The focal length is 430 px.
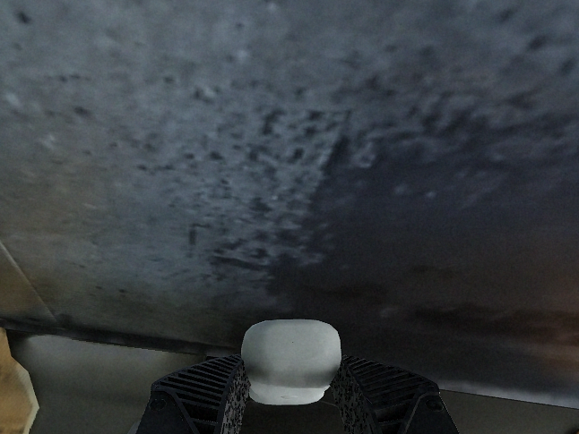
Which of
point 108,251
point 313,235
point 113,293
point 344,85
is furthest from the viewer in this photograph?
point 113,293

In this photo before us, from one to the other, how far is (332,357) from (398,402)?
2.9cm

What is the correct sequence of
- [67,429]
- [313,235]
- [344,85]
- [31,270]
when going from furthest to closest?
[67,429] → [31,270] → [313,235] → [344,85]

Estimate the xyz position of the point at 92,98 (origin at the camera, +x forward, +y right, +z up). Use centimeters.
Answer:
(17.7, -8.2, 4.9)

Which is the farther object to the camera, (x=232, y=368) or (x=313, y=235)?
(x=313, y=235)

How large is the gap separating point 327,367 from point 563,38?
0.446 feet

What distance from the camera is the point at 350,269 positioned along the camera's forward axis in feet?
0.937

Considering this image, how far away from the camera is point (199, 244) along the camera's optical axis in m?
0.272

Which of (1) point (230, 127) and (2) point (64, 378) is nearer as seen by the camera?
(1) point (230, 127)

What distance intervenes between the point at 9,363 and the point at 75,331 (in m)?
0.062

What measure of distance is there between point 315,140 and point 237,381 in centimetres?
10.3

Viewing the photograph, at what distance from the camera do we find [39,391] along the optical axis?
1.266 feet

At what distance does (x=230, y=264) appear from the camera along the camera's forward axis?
291mm

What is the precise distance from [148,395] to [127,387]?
0.068 ft

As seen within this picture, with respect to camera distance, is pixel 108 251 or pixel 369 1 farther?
pixel 108 251

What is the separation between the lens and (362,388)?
0.463 ft

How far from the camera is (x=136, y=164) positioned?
0.210 metres

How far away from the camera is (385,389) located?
143mm

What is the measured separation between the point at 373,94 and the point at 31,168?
0.570 feet

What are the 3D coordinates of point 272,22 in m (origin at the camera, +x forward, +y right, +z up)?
(0.145, -0.006, 0.065)

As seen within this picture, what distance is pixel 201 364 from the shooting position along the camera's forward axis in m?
0.158

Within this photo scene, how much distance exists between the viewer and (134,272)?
311 mm

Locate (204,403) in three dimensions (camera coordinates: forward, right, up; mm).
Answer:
(135, -26, -58)
